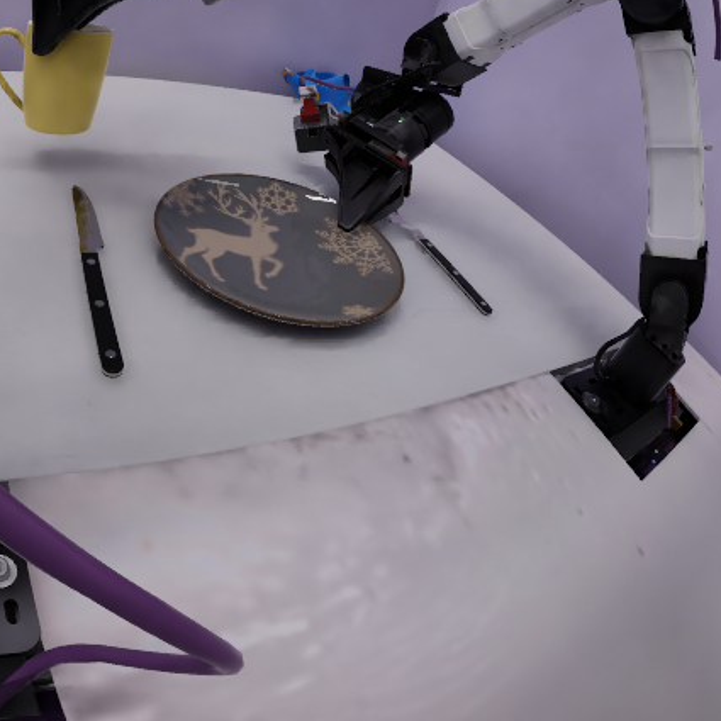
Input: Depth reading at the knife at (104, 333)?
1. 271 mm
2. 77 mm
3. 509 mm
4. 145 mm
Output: 1. 271 mm
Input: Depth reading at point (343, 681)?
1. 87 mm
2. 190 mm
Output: 2. 190 mm
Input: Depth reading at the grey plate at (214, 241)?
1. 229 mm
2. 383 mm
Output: 2. 383 mm
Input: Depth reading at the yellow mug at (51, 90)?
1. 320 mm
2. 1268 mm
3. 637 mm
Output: 1. 320 mm
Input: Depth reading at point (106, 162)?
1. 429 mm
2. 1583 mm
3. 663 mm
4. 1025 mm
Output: 1. 429 mm
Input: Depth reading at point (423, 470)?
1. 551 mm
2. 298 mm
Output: 2. 298 mm
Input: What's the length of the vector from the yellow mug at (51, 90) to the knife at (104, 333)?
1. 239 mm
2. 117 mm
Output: 1. 239 mm
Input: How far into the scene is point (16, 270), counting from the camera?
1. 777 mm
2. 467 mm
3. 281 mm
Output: 3. 281 mm
